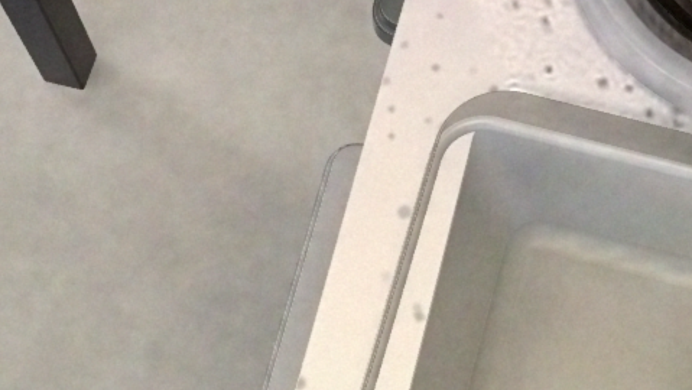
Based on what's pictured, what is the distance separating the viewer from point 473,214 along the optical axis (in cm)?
43.8

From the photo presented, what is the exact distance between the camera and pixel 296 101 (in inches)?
42.67

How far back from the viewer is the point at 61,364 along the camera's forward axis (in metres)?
1.015

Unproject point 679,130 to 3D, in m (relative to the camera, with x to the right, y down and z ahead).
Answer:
(0.106, -0.020, 0.414)

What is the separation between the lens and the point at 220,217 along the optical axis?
3.450 feet

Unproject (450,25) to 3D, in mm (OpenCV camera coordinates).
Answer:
(34, -56, 429)

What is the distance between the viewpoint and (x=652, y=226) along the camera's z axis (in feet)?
1.463

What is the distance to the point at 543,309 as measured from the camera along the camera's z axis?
1.522 feet

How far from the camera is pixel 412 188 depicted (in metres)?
0.410

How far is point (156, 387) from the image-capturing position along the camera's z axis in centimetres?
100.7

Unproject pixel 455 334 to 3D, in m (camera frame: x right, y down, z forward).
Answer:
(0.036, 0.046, 0.435)

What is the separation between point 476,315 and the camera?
0.448 m
